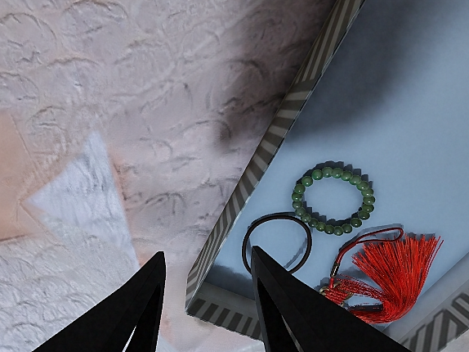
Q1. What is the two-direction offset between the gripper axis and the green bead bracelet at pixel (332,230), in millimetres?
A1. In the gripper's own frame, pointing the fingers straight at the green bead bracelet at pixel (332,230) calls for a shift of 102mm to the right and 29mm down.

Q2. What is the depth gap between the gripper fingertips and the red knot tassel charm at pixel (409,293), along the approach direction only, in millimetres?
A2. 47mm.

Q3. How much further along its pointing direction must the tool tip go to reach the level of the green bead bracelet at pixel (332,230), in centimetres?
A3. It's 6.0cm.

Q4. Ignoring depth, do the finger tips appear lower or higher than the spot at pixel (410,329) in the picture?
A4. In the picture, the finger tips appear higher than the spot at pixel (410,329).

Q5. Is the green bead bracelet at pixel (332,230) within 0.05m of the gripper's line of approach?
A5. no

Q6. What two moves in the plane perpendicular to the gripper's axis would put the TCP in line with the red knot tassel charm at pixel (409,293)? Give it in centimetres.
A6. The sideways and vertical offset from the gripper's axis to the red knot tassel charm at pixel (409,293) is 17.9cm to the right and 8.7cm down.

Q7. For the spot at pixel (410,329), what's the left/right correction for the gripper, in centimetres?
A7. Roughly 20.1cm to the right for the spot at pixel (410,329).

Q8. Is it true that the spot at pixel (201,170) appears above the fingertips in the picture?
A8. Yes.

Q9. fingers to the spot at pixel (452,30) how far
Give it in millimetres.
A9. About 206mm straight-line.

